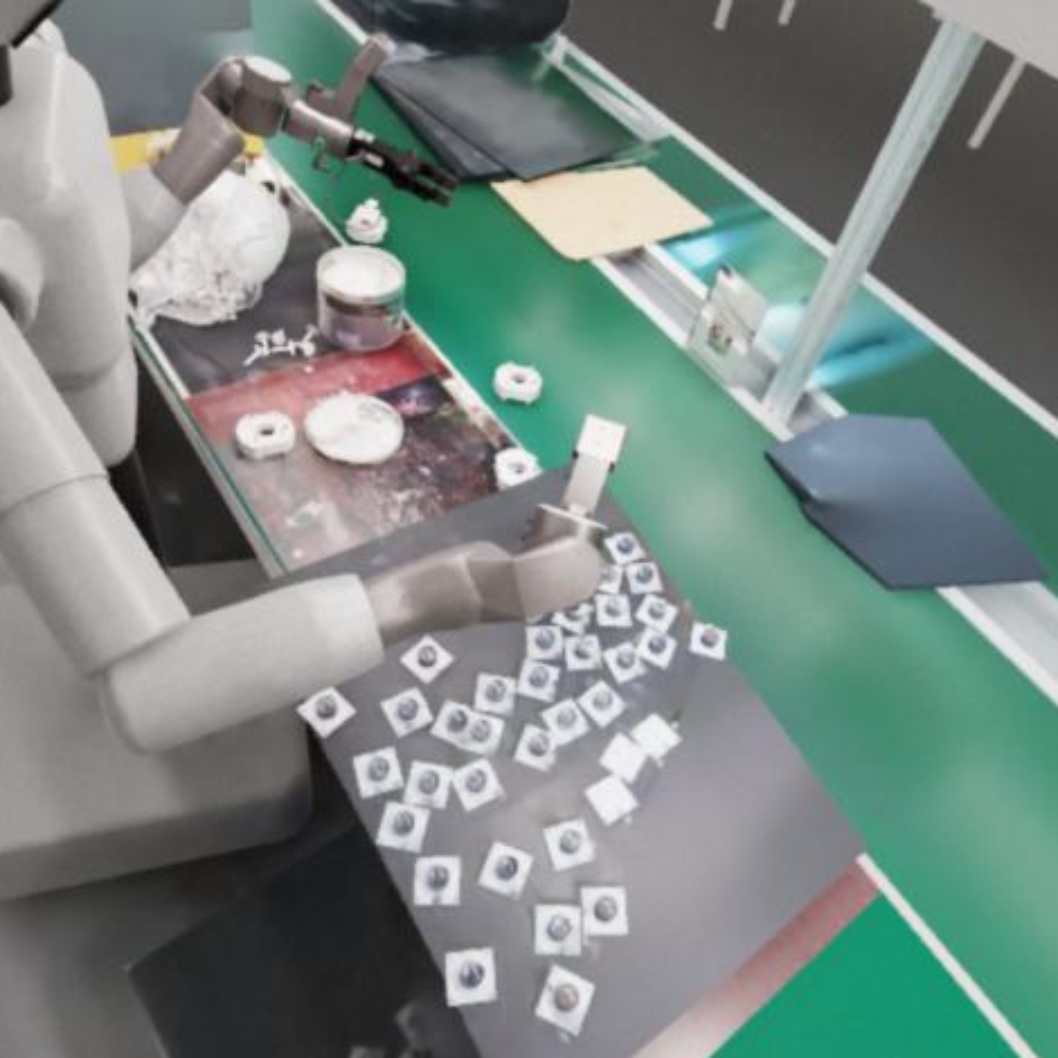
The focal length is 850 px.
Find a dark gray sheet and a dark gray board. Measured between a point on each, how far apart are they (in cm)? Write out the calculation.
Dark gray sheet: pixel (689, 917), depth ≈ 83.5 cm
Dark gray board: pixel (496, 91), depth ≈ 194.7 cm
Difference across the image ≈ 138.3 cm
Depth difference = 194.7 - 83.5 = 111.2 cm
Straight-line distance = √(difference across the image² + depth difference²) = √(138.3² + 111.2²) = 177.5 cm
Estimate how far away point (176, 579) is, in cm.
155.1
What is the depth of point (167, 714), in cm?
59.8
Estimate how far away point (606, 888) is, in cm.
83.0
